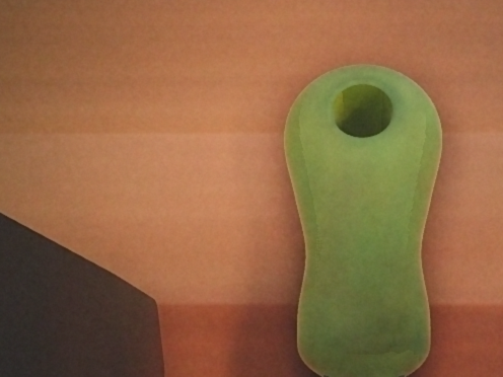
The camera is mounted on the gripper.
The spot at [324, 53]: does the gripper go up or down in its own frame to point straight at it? up
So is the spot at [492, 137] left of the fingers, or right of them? right
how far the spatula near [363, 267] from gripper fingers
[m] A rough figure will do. 0.01 metres
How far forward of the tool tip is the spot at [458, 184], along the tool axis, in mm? 36 millimetres
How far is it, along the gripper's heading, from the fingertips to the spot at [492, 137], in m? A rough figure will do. 0.04 metres
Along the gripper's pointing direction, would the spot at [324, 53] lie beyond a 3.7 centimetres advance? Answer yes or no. yes
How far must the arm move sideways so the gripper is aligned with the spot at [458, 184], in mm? right by 18 millimetres
